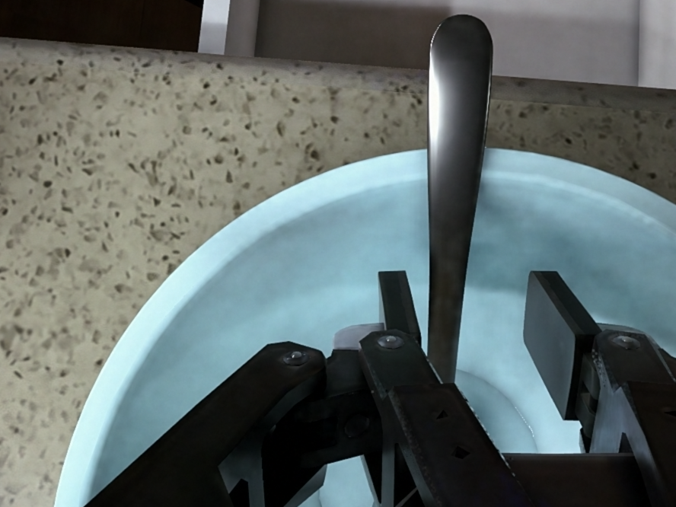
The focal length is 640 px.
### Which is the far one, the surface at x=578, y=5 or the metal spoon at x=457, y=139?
The surface at x=578, y=5

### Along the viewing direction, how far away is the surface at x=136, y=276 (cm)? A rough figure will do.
23 centimetres

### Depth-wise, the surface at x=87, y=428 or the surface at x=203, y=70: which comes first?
The surface at x=87, y=428

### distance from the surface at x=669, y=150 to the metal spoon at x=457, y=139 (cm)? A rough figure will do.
13 centimetres

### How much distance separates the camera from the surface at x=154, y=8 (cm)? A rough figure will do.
116 centimetres

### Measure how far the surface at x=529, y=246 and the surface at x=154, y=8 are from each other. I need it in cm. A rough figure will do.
114 centimetres

